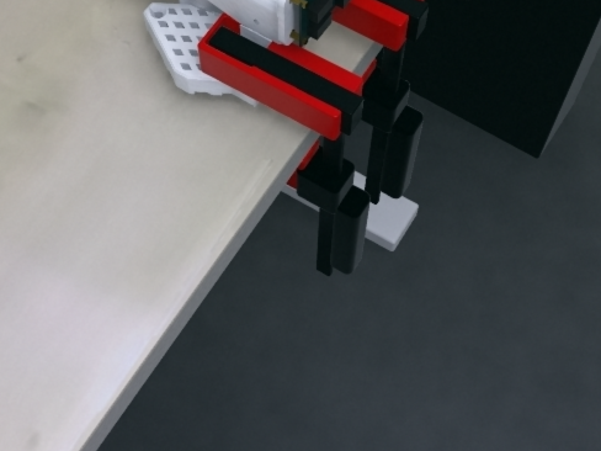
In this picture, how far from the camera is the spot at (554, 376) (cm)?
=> 126 cm
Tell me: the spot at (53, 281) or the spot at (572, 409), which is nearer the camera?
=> The spot at (53, 281)
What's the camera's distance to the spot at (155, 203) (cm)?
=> 54 cm
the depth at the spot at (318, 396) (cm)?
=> 125 cm
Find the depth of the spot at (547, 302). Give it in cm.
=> 131 cm
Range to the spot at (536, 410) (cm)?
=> 125 cm
